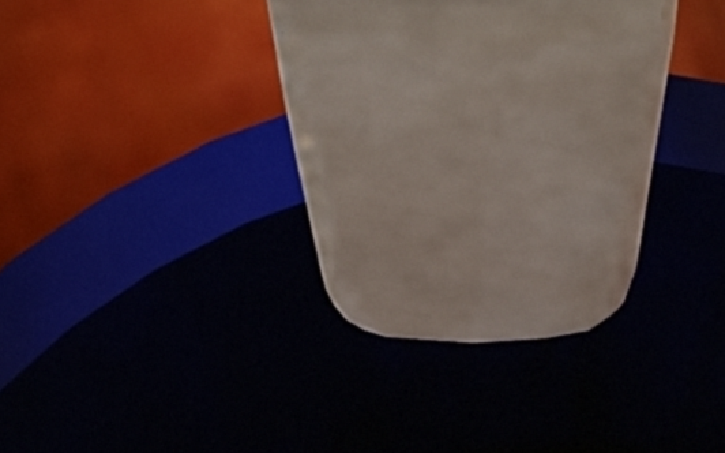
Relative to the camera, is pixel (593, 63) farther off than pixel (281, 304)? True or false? False.
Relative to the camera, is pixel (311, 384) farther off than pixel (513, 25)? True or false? True.
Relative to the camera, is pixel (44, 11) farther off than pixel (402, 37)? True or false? True.
